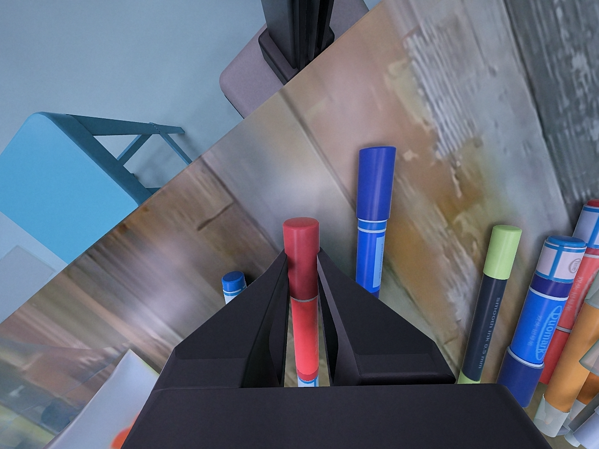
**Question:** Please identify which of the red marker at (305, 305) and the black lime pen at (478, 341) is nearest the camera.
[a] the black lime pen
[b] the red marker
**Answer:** b

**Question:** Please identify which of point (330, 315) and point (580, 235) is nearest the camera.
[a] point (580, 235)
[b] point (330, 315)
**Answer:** b

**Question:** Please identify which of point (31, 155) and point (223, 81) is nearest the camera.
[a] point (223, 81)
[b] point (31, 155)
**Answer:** b

